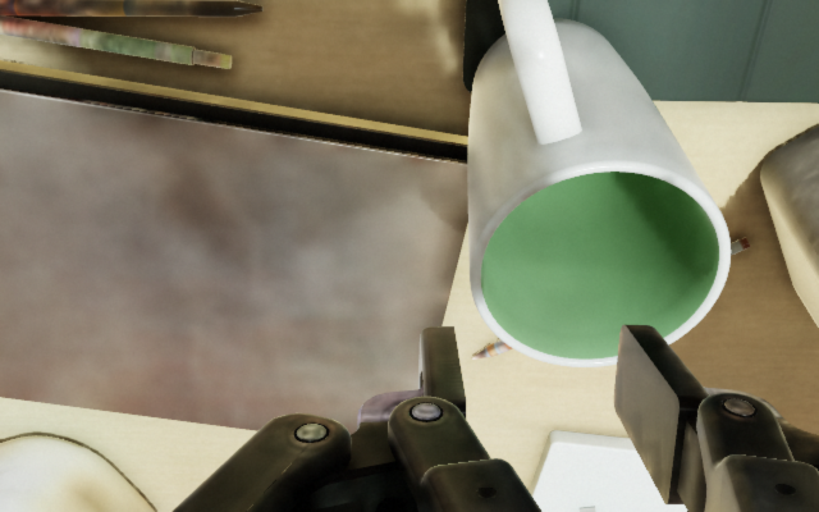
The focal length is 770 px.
Measure the gap from the fingertips to the green pencil near 96,36.
(A) 150 millimetres
(B) 299 millimetres
B
How far must you still advance to be level with the spot at 91,218?
(A) 493 millimetres
(B) 63 millimetres
(C) 125 millimetres
(D) 248 millimetres
D
Is the spot at 797,164 left or right of the gripper, and by how much?
(A) left by 167 millimetres
(B) right by 167 millimetres
B
How far should you strafe to line up with the spot at 91,218?
(A) right by 199 millimetres
(B) left by 199 millimetres
B
Check the distance from my fingertips to the spot at 774,238.
(A) 198 millimetres
(B) 325 millimetres
B
Would the spot at 797,164 remain out ahead of the end effector after it moves 150 millimetres forward?
(A) No
(B) Yes
B
